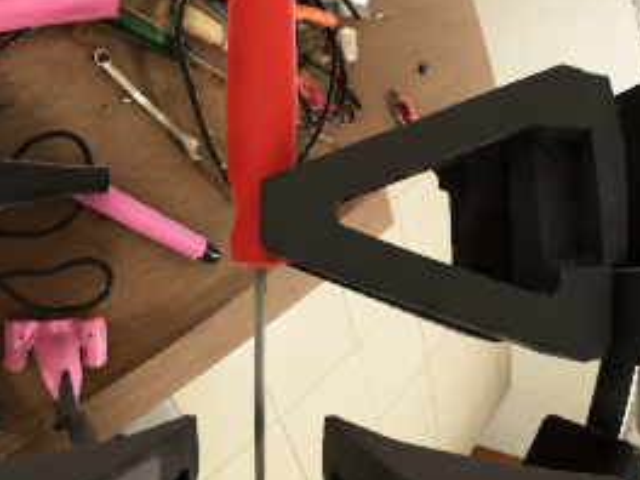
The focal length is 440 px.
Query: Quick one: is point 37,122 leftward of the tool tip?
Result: yes
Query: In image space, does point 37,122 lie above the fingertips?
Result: yes
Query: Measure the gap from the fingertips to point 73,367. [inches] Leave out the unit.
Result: 8.2
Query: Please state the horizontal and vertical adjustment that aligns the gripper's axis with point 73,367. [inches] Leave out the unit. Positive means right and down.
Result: -4.9, 2.2
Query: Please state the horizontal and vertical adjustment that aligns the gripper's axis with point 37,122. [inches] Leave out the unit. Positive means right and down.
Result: -6.2, -4.2
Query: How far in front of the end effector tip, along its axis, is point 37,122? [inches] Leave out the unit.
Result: 7.2
